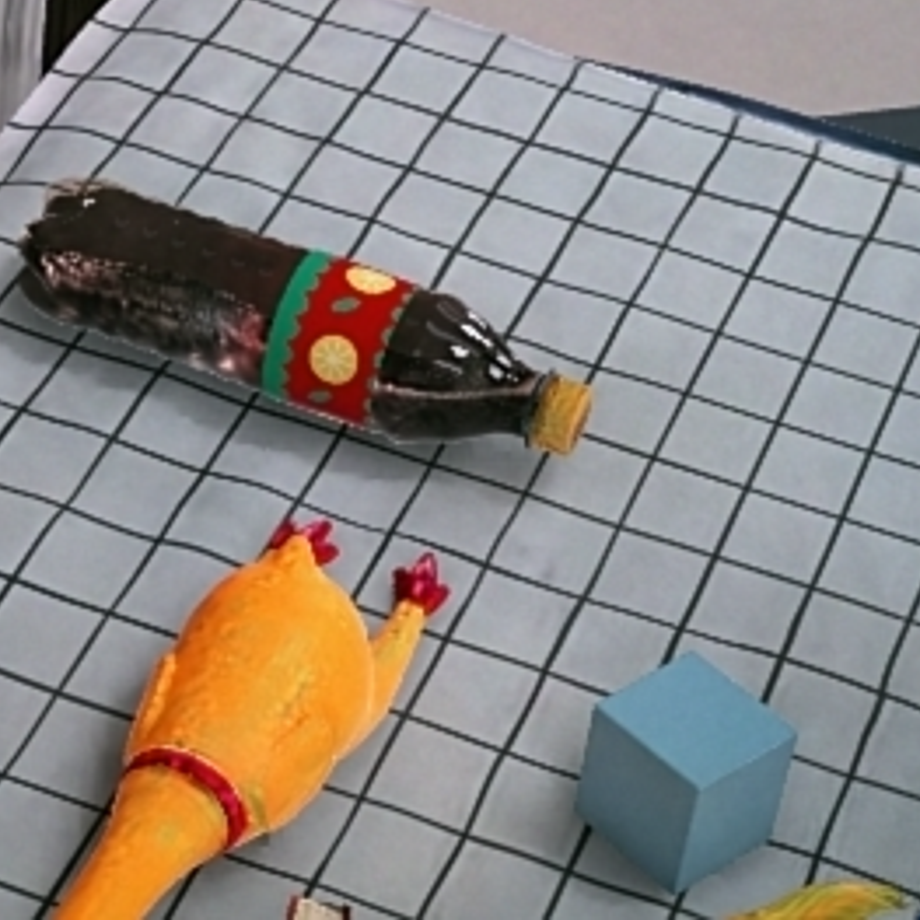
nearer of the orange rubber chicken at (229, 673) and the cola bottle at (159, 250) ... The orange rubber chicken.
